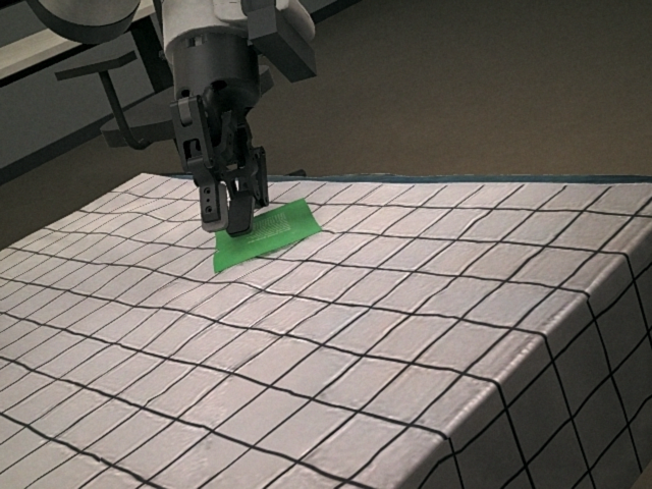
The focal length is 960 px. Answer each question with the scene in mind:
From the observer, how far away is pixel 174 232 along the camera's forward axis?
91.0 centimetres

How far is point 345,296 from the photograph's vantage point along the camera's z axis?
659 mm

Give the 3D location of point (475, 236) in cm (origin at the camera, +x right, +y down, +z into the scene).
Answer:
(10.5, -0.5, 67.7)

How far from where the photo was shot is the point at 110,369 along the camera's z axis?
2.207ft

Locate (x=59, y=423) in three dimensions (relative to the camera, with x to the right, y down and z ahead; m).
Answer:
(-0.172, 0.115, 0.622)

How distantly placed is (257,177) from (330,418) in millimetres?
387

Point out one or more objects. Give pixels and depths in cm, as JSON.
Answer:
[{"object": "flat green packet", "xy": [279, 232], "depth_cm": 80.5}]

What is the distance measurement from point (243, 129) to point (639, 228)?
0.361 metres

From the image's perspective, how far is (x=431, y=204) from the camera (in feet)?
2.507

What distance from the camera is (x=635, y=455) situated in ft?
1.948

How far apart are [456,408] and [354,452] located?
5.7 cm

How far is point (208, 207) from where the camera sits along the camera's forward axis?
0.780m

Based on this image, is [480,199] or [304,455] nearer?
[304,455]

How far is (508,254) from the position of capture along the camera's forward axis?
0.634m

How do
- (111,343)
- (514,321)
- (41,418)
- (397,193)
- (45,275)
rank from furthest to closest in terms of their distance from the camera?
(45,275) > (397,193) > (111,343) > (41,418) > (514,321)

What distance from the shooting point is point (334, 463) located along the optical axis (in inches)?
18.89

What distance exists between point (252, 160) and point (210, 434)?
1.137 feet

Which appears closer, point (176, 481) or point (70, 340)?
point (176, 481)
